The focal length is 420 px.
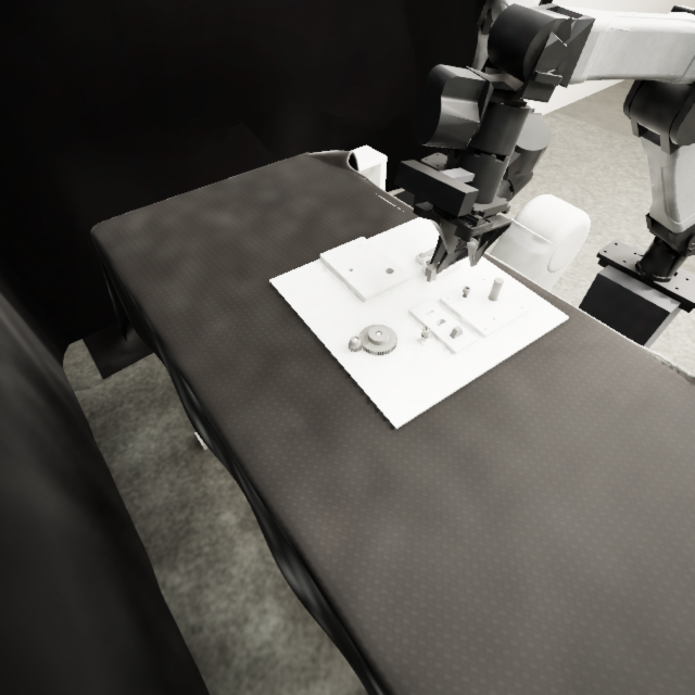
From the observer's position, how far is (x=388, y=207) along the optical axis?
96.9cm

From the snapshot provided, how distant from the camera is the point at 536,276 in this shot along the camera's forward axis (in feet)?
3.17

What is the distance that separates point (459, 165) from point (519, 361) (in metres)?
0.33

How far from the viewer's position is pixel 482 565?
0.48 metres

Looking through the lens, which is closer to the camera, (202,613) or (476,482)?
(476,482)

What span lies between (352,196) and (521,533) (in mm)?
792

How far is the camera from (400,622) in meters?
0.45

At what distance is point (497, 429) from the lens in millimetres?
596

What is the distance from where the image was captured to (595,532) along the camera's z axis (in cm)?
50.5

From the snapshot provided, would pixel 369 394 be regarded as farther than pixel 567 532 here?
Yes

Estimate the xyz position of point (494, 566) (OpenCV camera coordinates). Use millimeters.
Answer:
(168, 250, 482)

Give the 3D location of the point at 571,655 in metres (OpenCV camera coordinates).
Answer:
(0.228, 0.313, 0.428)

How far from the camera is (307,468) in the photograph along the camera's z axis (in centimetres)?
55.9

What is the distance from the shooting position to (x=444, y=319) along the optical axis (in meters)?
0.72

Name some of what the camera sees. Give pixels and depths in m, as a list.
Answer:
- large gray gear [374, 342]: 0.675 m

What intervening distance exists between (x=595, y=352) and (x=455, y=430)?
290 millimetres

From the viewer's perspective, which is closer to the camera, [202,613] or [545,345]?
[545,345]

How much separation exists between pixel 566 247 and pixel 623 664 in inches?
30.98
